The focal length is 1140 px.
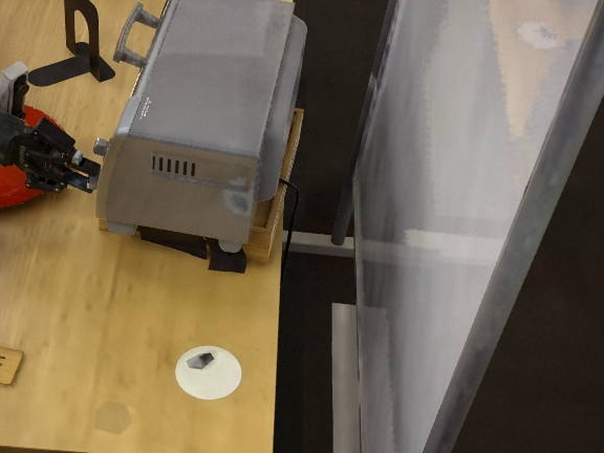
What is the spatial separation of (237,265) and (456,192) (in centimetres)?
37.3

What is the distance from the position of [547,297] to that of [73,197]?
139.8 centimetres

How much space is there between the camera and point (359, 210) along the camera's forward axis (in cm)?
239.0

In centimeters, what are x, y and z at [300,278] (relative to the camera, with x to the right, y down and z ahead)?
(-0.4, 12.3, 270.3)

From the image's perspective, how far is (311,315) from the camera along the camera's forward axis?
2.63m

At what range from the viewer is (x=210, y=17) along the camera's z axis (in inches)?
68.63

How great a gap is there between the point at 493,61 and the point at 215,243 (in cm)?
52.7

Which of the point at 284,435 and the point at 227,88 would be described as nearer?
the point at 227,88

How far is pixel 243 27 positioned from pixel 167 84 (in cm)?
18.9

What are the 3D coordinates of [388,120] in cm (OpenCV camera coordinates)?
(16.4, -20.1, 215.3)

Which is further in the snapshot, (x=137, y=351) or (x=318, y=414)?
(x=318, y=414)

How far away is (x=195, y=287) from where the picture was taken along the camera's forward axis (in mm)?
1675

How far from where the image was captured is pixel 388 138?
212.7 centimetres

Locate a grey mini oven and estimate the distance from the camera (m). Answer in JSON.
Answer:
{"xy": [184, 105], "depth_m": 1.582}

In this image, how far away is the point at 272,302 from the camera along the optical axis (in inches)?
65.87

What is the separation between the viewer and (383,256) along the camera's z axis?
2033 mm

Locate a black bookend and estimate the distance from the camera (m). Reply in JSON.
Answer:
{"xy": [69, 70], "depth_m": 1.997}

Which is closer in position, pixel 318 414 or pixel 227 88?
pixel 227 88

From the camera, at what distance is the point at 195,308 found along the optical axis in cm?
164.7
